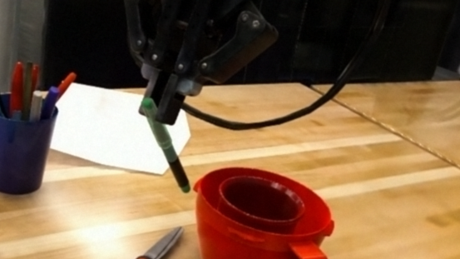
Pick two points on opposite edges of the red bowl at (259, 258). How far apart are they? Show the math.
True size ≈ 12.3 cm
Opposite edges: (195, 217), (320, 246)
Size in the image = √((320 − 195)² + (246 − 217)²) = 128 px
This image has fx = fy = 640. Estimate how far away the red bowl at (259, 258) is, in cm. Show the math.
Depth = focal length × true size / size in the image = 640 × 12.3 / 128 = 61.5 cm
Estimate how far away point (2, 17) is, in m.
1.704
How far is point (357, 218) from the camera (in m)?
0.821
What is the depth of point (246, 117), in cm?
109.0
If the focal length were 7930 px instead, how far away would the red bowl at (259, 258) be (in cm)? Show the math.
Depth = focal length × true size / size in the image = 7930 × 12.3 / 128 = 762.0 cm
